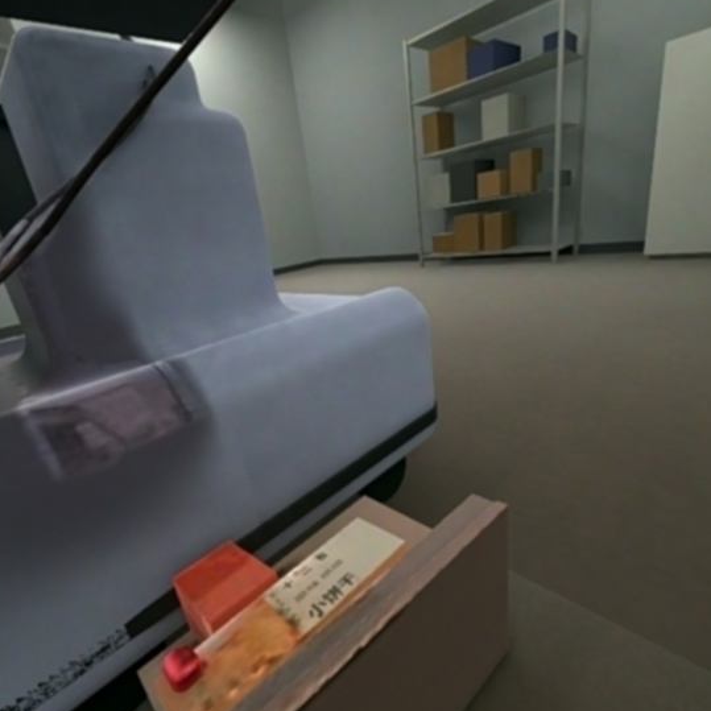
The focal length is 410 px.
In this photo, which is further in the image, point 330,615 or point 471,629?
point 471,629

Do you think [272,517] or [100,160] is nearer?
[100,160]

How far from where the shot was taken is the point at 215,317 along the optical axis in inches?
23.72

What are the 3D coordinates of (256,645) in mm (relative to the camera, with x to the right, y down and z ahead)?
(-77, 227, 312)

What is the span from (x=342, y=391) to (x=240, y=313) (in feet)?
0.670

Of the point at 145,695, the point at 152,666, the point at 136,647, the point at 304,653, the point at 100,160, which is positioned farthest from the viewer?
the point at 145,695

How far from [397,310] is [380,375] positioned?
109 millimetres

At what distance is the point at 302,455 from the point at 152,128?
0.454 m

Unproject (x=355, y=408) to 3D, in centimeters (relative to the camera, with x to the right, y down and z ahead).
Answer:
(0.0, 7.7, 59.3)

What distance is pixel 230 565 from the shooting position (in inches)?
15.58

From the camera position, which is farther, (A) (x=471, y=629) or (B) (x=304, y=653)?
(A) (x=471, y=629)

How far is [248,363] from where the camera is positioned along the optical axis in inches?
18.71

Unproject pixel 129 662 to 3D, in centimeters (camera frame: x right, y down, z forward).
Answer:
(-23.0, 31.3, 40.3)

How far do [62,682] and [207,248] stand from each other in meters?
0.506

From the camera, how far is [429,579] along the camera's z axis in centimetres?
34.6

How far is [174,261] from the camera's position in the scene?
55.4 cm

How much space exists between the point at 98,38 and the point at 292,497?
23.70 inches

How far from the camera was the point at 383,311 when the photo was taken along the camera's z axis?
0.633 metres

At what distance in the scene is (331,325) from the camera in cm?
56.7

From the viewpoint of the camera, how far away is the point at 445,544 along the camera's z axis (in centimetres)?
38.7

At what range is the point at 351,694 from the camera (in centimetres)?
29.8

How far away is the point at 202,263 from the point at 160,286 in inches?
2.73

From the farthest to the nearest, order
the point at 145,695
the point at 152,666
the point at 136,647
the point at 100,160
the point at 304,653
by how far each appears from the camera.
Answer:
the point at 145,695 → the point at 136,647 → the point at 152,666 → the point at 100,160 → the point at 304,653
